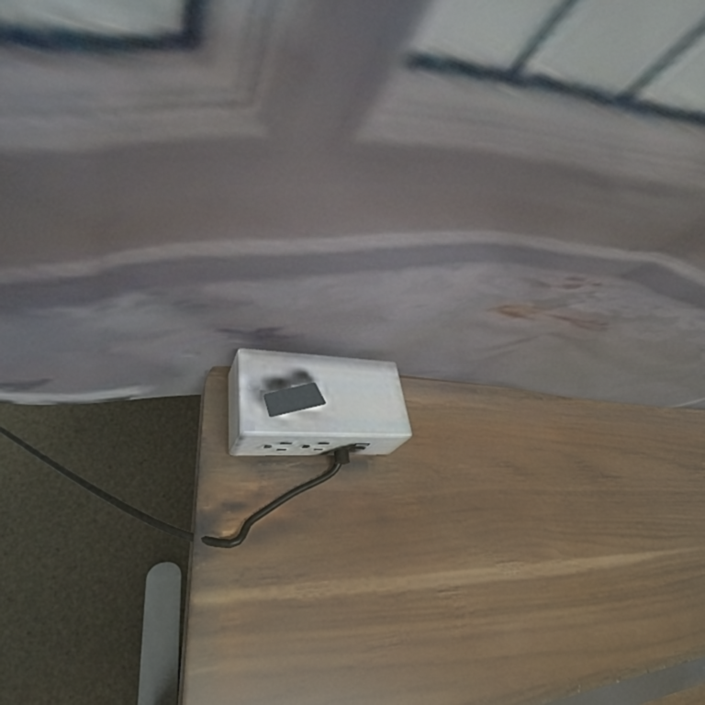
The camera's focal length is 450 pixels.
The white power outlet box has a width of 8.0 centimeters.
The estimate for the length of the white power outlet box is 14.2 centimeters.
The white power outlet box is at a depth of 34.1 centimeters.
